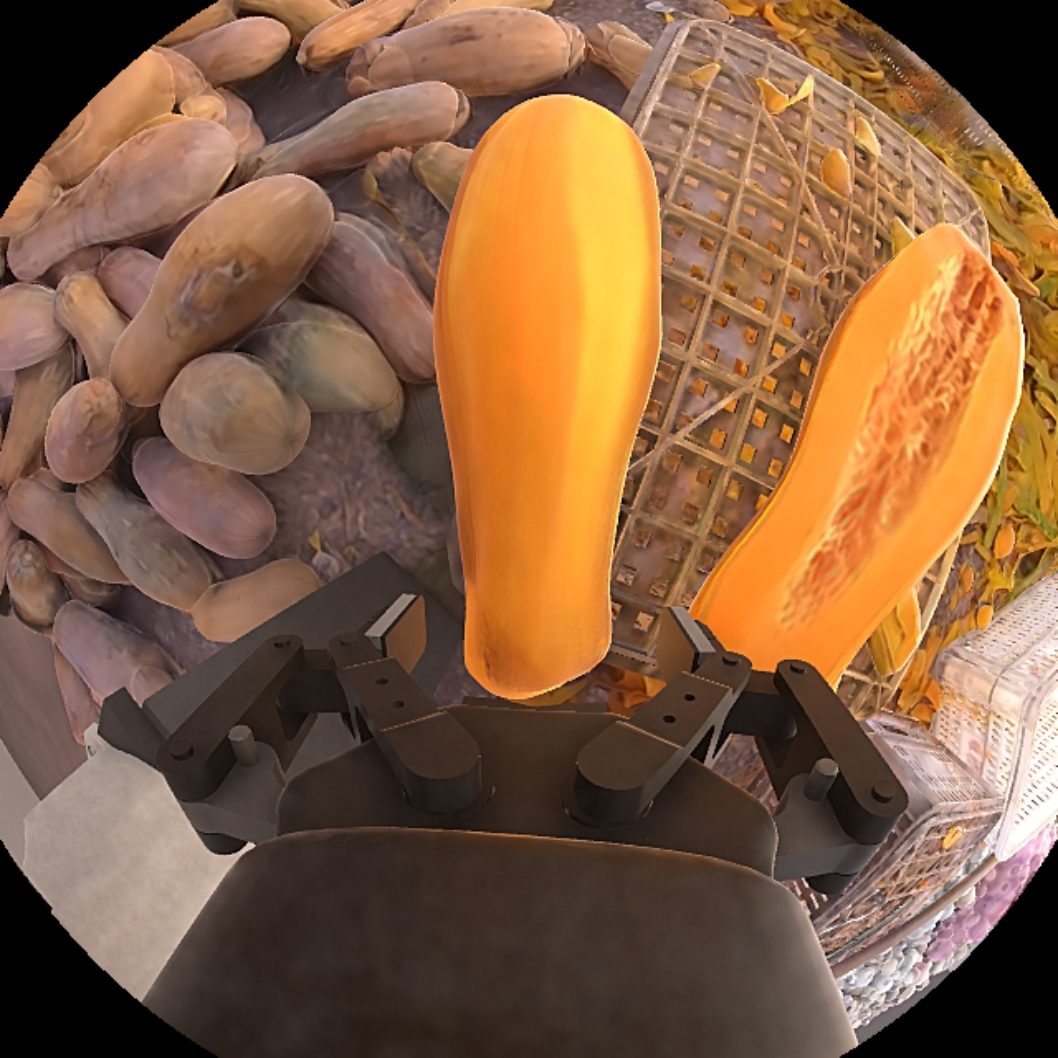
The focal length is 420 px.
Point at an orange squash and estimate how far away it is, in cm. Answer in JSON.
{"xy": [514, 364], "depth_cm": 13.8}
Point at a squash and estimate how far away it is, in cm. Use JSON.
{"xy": [164, 549], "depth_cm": 41.1}
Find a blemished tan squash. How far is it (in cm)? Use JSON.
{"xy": [248, 270], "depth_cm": 28.1}
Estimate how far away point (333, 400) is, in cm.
40.6
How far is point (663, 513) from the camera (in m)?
0.210
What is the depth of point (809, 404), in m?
0.152
